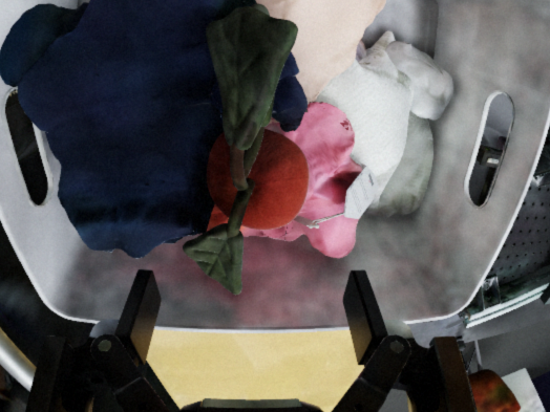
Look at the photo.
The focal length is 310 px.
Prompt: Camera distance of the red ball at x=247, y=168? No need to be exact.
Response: about 20 centimetres

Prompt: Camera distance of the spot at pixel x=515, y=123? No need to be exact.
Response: about 18 centimetres

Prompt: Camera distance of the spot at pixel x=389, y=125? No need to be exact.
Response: about 24 centimetres

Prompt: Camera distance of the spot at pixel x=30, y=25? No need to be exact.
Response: about 16 centimetres

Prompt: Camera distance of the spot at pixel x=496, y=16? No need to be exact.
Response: about 17 centimetres

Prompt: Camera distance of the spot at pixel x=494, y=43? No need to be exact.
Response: about 18 centimetres

